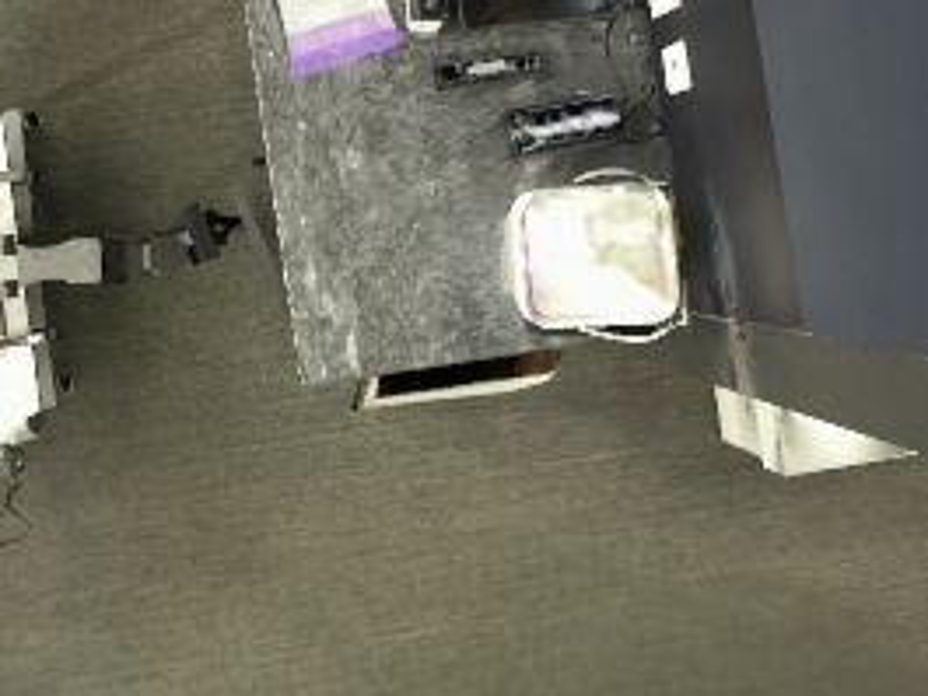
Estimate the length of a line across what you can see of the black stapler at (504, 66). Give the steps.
Physical size ≈ 17.0 cm
Endpoints: (434, 78), (542, 60)
Size in pixels = sqrt((542 - 434)^2 + (78 - 60)^2) = 109 px
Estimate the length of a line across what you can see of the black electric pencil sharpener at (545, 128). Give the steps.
Physical size ≈ 17.3 cm
Endpoints: (504, 137), (619, 114)
Size in pixels = sqrt((619 - 504)^2 + (137 - 114)^2) = 117 px
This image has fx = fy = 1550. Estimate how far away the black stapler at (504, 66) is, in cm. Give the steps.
Depth = focal length * physical size / size in pixels = 1550 * 17.0 / 109 = 241.7 cm
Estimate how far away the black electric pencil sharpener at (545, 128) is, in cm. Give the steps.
Depth = focal length * physical size / size in pixels = 1550 * 17.3 / 117 = 229.2 cm
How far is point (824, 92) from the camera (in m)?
1.726
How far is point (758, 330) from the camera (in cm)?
209.8
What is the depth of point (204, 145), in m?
3.244
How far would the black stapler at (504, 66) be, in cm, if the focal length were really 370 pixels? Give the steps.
Depth = focal length * physical size / size in pixels = 370 * 17.0 / 109 = 57.7 cm
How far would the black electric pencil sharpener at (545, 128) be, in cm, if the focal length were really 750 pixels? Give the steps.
Depth = focal length * physical size / size in pixels = 750 * 17.3 / 117 = 110.9 cm
